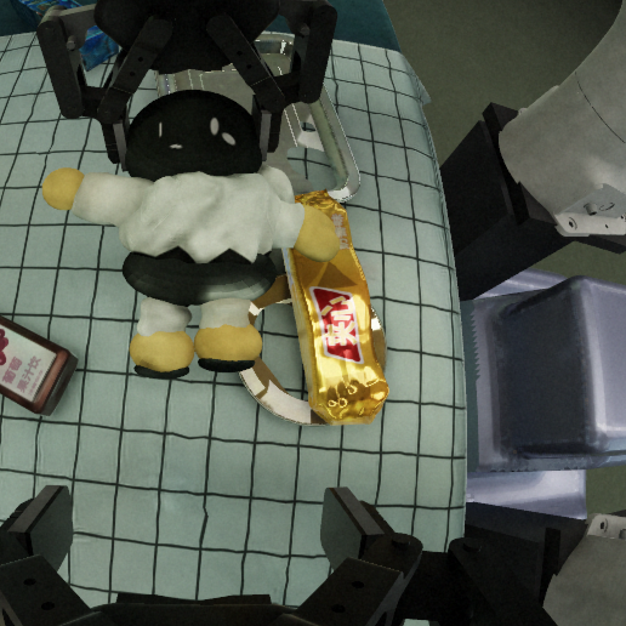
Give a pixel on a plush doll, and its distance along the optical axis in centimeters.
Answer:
[214,174], 22.7 centimeters

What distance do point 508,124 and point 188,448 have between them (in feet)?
1.720

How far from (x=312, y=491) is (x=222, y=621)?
298 millimetres

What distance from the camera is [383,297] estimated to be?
417mm

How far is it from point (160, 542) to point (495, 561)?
0.985ft

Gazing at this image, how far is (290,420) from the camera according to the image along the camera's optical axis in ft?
1.149

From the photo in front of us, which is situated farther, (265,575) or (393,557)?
(265,575)

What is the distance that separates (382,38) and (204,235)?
1.666 ft

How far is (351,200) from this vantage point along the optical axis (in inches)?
17.22

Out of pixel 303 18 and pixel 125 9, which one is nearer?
pixel 125 9

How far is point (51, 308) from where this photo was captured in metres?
0.342

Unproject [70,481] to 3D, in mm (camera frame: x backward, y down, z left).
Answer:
(-303, 132, 192)

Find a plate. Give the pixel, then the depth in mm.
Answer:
(271, 399), 356 mm

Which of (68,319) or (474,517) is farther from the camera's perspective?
(474,517)

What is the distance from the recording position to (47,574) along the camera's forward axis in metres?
0.061

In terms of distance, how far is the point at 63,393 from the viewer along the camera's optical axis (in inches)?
12.78

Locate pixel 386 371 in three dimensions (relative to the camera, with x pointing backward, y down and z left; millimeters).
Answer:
(-396, 50, -66)

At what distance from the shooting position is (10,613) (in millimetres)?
50

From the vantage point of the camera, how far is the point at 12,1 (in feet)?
1.334
